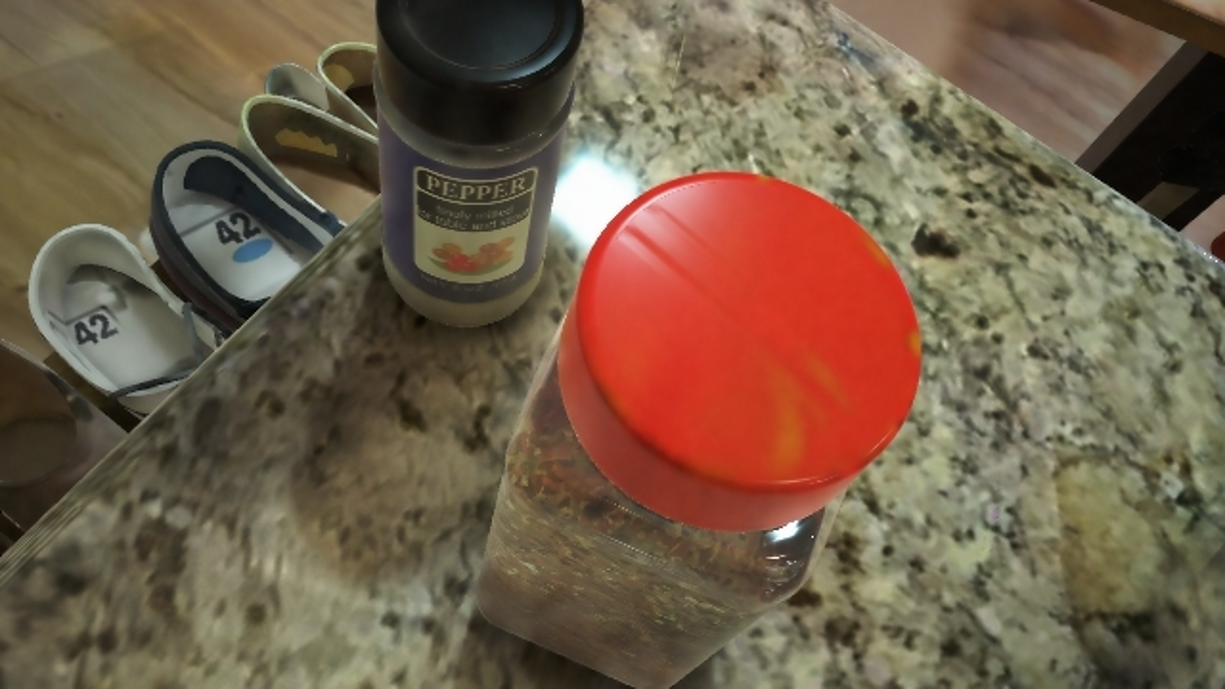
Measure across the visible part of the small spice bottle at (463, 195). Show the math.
True size: about 4.3 cm
Edge pixels: (381, 187), (552, 204)
Size in the image = sqrt((552 - 381)^2 + (204 - 187)^2) = 172 px
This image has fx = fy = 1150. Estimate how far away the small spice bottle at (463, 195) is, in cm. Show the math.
Depth = focal length * true size / size in the image = 1150 * 4.3 / 172 = 28.8 cm
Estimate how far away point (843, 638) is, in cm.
31.0
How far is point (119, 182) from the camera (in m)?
1.276
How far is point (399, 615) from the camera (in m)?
0.294
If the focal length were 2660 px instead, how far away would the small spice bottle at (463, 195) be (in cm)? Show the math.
Depth = focal length * true size / size in the image = 2660 * 4.3 / 172 = 66.5 cm
